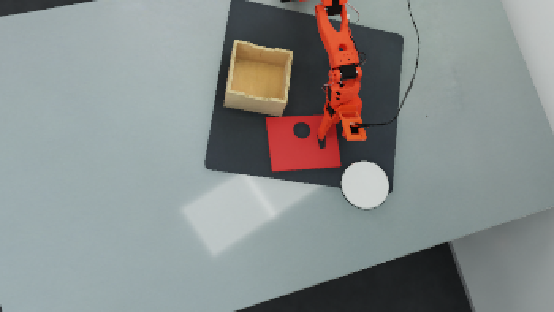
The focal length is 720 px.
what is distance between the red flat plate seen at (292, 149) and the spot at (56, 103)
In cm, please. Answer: 48
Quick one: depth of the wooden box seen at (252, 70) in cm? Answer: 156
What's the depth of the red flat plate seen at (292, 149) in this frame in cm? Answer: 153
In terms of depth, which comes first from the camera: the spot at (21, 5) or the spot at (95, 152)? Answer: spot at (95, 152)
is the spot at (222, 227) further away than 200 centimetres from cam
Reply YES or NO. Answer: NO
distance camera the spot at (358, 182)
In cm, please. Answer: 153
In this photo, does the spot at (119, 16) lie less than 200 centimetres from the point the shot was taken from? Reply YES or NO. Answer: YES
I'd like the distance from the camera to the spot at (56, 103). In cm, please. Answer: 148
